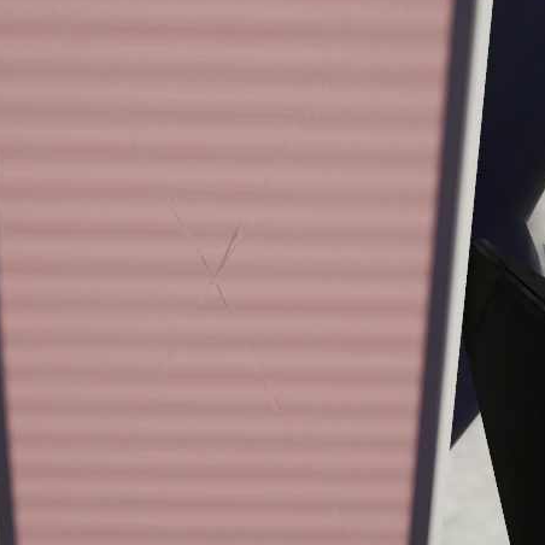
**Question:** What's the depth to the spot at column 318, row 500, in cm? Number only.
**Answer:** 17

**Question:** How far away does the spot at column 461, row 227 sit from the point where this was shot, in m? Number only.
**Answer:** 0.15

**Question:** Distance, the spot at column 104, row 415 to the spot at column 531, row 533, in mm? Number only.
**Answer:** 73

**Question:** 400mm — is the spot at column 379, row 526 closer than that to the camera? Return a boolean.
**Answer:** True

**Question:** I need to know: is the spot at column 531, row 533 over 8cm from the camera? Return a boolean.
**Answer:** True

